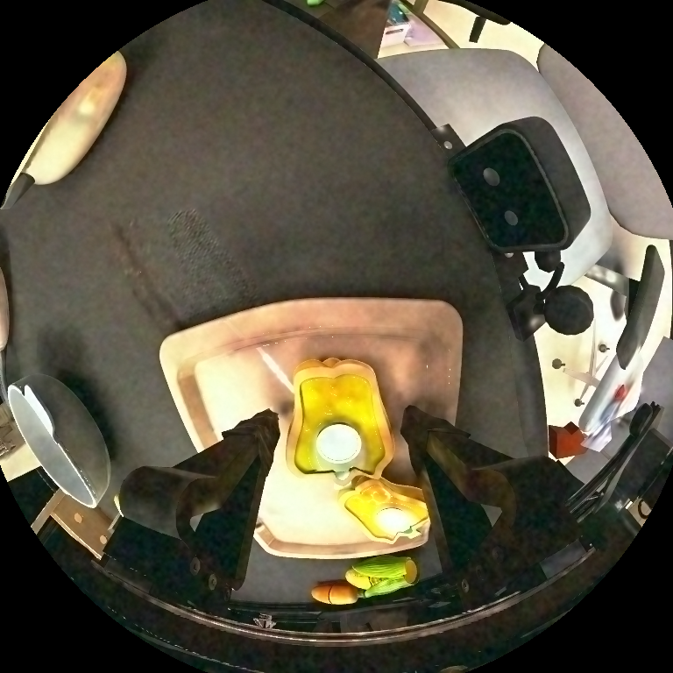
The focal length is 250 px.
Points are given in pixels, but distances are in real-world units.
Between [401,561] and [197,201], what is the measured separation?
0.302m

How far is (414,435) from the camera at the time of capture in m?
0.094

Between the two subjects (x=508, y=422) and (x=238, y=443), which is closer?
(x=238, y=443)

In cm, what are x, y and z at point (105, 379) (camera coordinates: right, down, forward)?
(-15.9, 2.9, 11.7)

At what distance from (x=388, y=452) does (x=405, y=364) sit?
4.1 cm

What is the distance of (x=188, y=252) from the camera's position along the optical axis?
9.6 centimetres

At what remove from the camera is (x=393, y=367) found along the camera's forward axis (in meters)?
0.112

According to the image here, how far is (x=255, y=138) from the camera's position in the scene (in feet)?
0.266

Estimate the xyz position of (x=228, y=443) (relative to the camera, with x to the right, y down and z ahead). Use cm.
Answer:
(-3.7, 3.7, 7.4)

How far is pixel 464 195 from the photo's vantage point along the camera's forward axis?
8.2cm

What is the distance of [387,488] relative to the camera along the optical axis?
115mm

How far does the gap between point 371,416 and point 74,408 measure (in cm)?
20.4

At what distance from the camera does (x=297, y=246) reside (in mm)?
98

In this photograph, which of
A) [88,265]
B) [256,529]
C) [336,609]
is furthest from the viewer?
[336,609]

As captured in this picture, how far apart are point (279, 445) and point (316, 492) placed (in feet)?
0.152

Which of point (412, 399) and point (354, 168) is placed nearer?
point (354, 168)

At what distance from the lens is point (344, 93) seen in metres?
0.074
